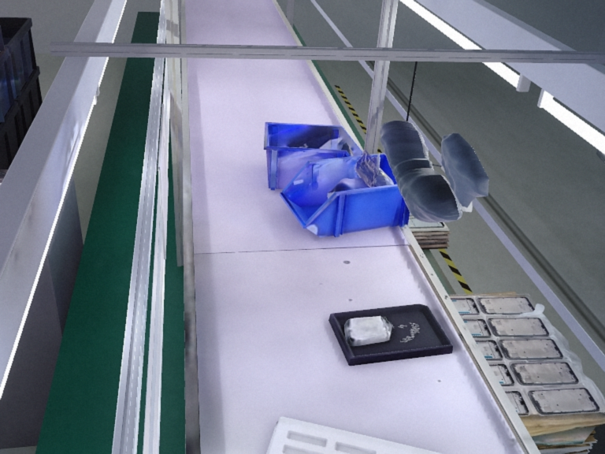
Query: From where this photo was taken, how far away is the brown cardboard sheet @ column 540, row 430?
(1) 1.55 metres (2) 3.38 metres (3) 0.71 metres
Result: (1)
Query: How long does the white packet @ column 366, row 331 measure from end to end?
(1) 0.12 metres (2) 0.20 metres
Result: (1)
